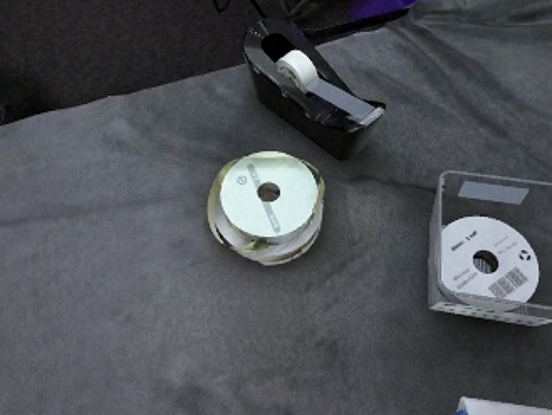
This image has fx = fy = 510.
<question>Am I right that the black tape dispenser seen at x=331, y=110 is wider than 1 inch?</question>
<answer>Yes.</answer>
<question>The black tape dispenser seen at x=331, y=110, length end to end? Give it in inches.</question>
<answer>6.2 inches.</answer>
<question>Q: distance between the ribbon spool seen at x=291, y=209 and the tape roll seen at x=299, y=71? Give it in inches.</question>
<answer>5.3 inches.</answer>
